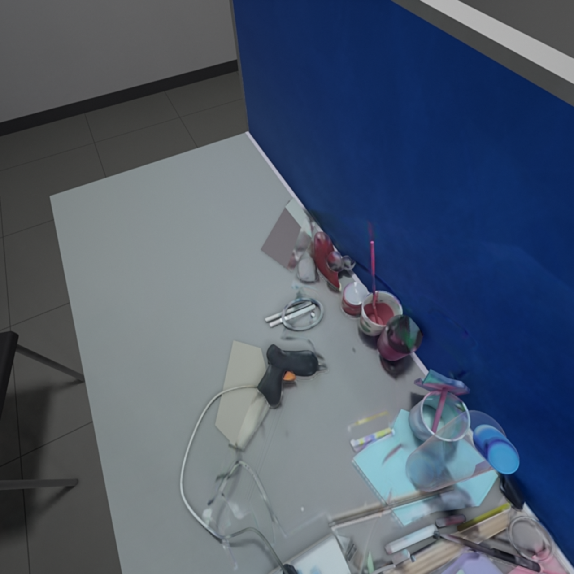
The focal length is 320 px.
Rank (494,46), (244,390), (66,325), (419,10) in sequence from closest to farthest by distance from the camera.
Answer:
(494,46)
(419,10)
(244,390)
(66,325)

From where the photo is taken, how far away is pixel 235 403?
577 millimetres

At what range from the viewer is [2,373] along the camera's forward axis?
904mm

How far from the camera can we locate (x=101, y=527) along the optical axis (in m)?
1.090

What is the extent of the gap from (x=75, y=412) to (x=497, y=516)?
4.676 ft

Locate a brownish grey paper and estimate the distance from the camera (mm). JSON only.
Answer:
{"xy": [278, 244], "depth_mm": 759}

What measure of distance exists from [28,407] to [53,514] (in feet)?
1.384

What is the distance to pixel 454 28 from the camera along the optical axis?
30.4cm

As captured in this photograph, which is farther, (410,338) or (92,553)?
(92,553)

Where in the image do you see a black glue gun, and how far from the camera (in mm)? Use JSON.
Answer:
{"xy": [276, 369], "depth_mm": 592}

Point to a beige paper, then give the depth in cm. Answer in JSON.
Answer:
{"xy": [237, 427], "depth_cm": 55.6}

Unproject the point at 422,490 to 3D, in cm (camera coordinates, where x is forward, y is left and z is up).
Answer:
(50.6, -21.5, -32.4)

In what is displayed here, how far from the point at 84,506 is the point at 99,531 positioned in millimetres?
101

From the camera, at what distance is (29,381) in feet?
4.412

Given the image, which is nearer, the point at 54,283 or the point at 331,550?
the point at 331,550

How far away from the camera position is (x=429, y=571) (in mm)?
454

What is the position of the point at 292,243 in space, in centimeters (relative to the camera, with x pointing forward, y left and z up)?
(76.0, -1.2, 10.4)

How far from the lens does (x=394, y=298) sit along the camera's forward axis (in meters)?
0.591

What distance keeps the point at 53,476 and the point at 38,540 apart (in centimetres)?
18.4

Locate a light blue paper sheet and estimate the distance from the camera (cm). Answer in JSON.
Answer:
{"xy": [384, 461], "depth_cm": 52.7}

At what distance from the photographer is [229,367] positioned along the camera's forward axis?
610 mm

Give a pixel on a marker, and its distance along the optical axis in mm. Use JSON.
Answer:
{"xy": [415, 537], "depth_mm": 469}
